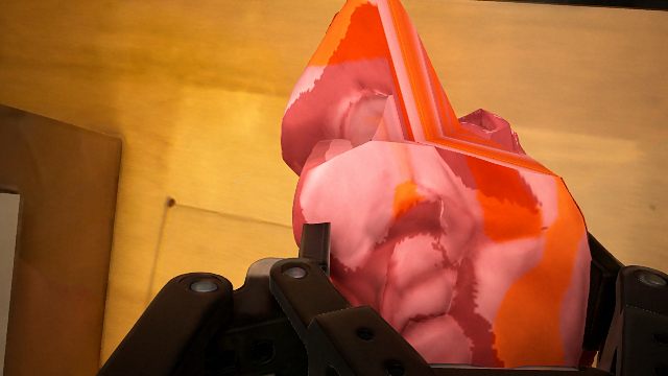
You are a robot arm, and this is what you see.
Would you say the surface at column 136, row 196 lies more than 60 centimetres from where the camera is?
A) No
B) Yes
A) No
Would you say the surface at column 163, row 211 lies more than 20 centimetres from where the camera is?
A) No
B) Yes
B) Yes
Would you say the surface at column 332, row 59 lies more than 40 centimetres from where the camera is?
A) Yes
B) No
B) No
